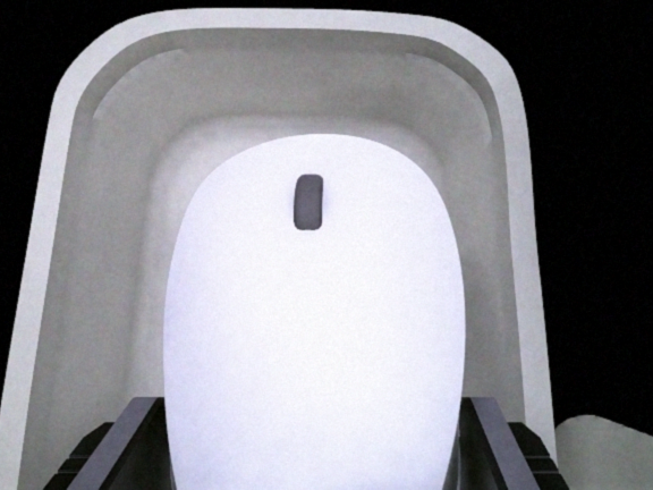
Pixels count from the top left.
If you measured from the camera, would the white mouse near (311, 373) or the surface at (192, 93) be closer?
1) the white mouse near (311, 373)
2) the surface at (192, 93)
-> 1
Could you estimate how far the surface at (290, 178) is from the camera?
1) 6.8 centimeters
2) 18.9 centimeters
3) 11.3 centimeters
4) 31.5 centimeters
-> 3
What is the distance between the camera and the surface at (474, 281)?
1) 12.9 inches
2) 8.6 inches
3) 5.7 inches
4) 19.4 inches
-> 3
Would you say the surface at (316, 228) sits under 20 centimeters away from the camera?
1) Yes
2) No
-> 1
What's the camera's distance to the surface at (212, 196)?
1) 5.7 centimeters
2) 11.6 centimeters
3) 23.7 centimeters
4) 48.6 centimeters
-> 2
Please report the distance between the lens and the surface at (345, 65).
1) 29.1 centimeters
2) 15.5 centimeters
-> 2
